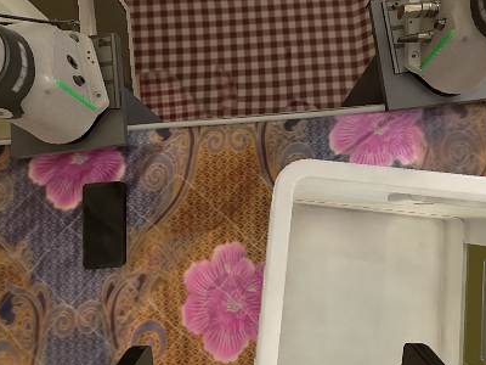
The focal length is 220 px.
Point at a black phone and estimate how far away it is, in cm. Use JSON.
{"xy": [100, 218], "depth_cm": 45.0}
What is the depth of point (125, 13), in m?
1.013
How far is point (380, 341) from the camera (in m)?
0.426
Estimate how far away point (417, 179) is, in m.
0.165
